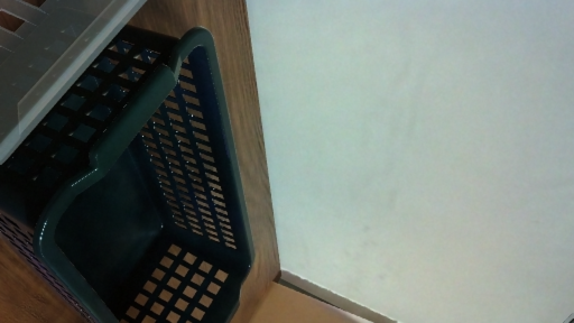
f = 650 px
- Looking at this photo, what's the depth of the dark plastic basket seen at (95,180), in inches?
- approx. 10.3 inches
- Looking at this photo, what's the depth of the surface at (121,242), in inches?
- approx. 19.7 inches
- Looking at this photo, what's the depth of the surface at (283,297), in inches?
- approx. 39.8 inches
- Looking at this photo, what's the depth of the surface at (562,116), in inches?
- approx. 18.3 inches
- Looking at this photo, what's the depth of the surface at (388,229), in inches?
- approx. 29.4 inches
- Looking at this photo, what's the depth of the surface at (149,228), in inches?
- approx. 21.0 inches
